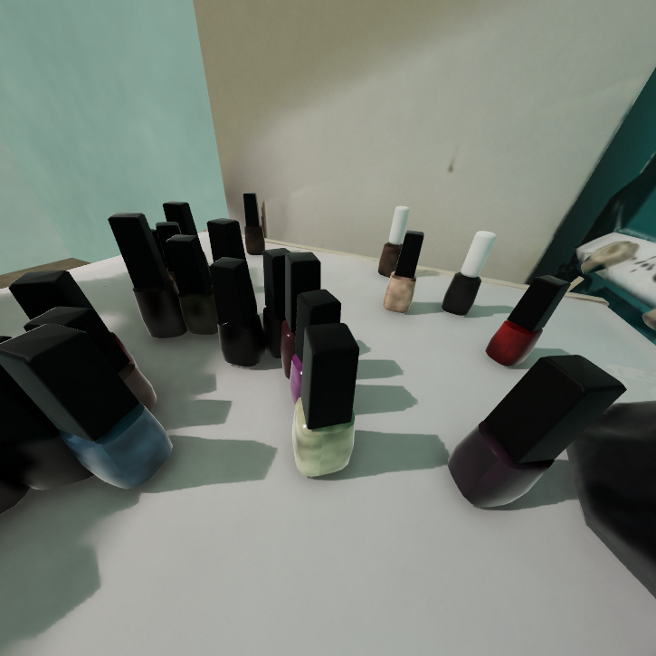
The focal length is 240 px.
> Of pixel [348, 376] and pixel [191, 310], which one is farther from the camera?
Pixel [191, 310].
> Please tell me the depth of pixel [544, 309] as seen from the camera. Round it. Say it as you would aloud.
Seventeen centimetres.
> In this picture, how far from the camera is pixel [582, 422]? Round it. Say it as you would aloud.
Eight centimetres.
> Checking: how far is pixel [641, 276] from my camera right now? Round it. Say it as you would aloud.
Twenty-nine centimetres.
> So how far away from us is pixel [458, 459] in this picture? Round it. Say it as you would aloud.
Eleven centimetres.
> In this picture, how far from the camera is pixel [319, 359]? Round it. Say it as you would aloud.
Eight centimetres.
